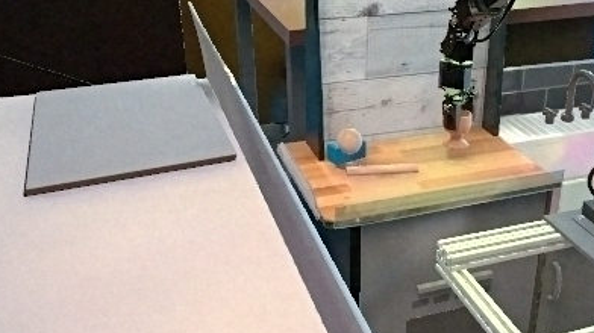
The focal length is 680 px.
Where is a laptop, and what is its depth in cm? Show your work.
Location: (138, 146)
Edge pixels: (28, 145), (216, 113)
Size in pixels = √((216 − 28)² + (145 − 113)²) = 191 px
Actual size ≈ 21.3 cm
Distance = focal length × actual size / size in pixels = 680 × 21.3 / 191 = 75.8 cm
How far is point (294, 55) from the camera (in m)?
1.359
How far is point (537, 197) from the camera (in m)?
1.113
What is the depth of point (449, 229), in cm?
107.3
